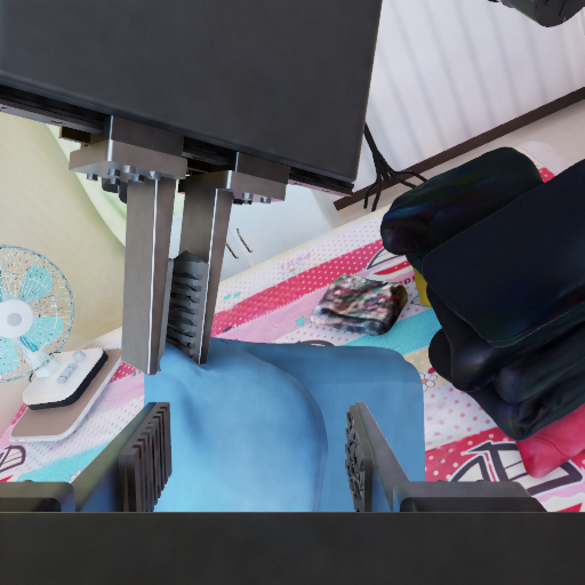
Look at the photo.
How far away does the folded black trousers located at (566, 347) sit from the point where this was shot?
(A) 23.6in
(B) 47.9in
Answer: (A)
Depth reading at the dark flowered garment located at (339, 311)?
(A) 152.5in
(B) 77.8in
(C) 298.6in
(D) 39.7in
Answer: (D)
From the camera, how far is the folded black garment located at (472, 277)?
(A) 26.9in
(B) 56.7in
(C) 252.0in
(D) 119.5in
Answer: (A)
